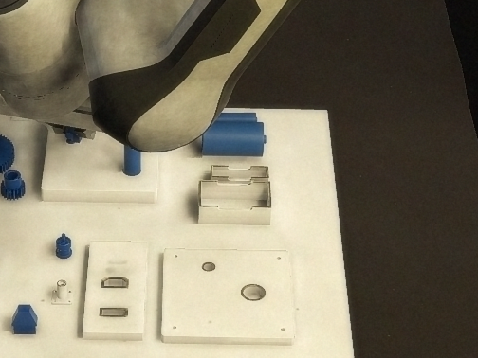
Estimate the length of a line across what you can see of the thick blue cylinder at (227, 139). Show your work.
Physical span ~ 6.2 cm
Edges: (202, 139), (266, 139)
Span in the image = 266 - 202 = 64 px
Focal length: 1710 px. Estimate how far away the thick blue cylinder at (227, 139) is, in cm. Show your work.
Distance from the camera = focal length * physical span / span in the image = 1710 * 6.2 / 64 = 165.7 cm
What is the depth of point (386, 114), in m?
1.708
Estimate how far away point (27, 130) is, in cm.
166.2
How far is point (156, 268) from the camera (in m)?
1.493
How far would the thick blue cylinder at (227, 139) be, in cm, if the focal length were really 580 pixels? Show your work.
Distance from the camera = focal length * physical span / span in the image = 580 * 6.2 / 64 = 56.2 cm
